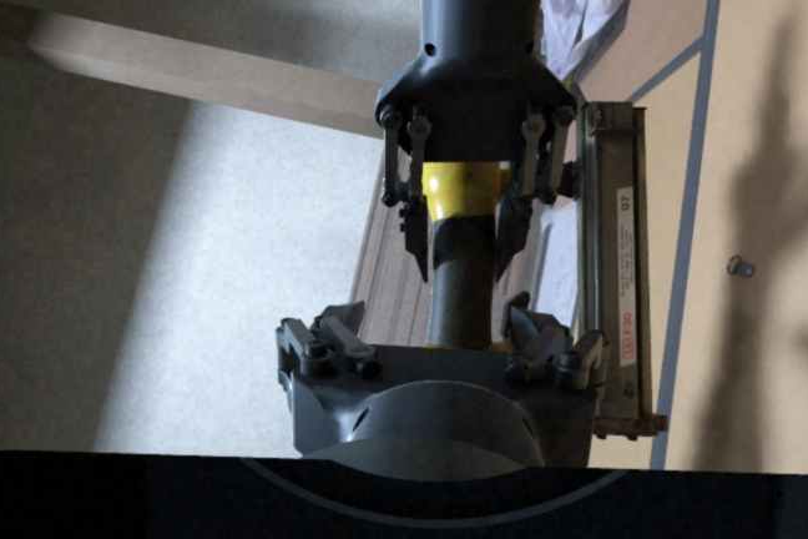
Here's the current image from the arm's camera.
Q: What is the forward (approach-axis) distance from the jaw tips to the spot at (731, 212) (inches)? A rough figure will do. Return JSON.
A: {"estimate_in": 3}
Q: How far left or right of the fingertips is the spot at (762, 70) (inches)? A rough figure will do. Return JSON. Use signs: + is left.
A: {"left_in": -9}
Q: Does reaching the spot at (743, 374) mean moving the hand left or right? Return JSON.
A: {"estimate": "right"}
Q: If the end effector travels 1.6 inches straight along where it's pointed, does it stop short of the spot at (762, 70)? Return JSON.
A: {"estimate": true}
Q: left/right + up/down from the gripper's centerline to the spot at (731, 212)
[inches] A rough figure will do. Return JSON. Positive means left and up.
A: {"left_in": -8, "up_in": 2}
